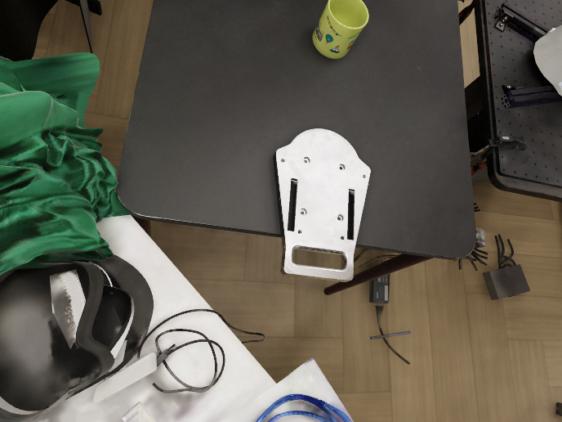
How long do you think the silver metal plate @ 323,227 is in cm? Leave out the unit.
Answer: 28.5
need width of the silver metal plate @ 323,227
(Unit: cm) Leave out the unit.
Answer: 16.3
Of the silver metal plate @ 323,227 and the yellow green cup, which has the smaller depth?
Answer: silver metal plate
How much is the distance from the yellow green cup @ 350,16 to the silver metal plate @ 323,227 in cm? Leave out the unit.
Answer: 45.0
